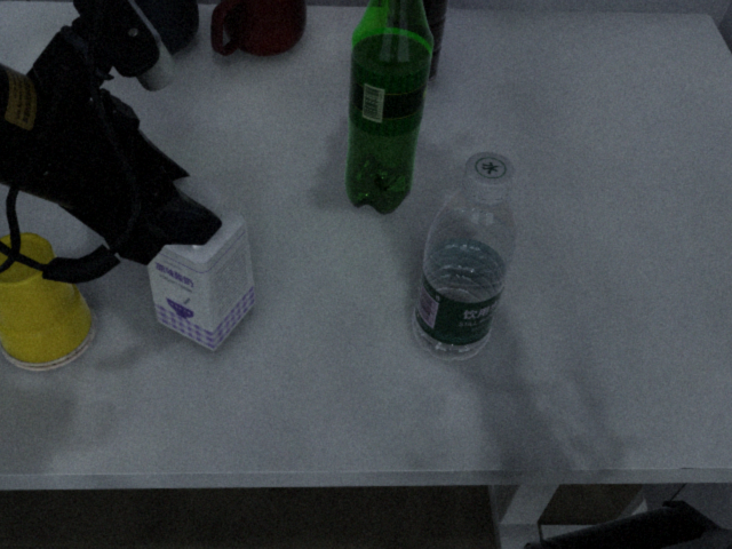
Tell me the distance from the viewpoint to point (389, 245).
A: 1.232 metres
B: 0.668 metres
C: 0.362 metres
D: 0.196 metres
B
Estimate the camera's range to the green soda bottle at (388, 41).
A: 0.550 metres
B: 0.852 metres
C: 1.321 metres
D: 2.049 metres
A
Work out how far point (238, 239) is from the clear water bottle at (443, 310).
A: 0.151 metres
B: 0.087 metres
A
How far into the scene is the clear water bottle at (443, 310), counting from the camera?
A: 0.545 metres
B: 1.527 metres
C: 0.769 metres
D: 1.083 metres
A
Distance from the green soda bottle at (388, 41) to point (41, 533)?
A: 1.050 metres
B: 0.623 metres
A
